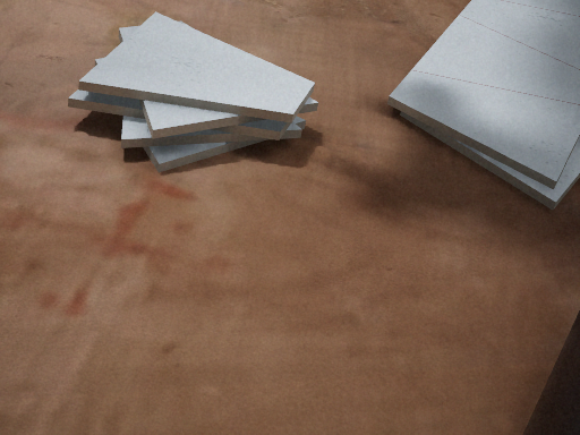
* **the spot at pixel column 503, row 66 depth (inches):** 30.9
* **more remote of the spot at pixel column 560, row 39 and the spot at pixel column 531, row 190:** spot at pixel column 560, row 39
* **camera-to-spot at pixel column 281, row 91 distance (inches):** 26.2
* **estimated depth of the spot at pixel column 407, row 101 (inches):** 28.3
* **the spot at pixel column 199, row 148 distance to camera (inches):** 25.4
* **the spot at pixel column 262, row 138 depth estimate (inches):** 26.1
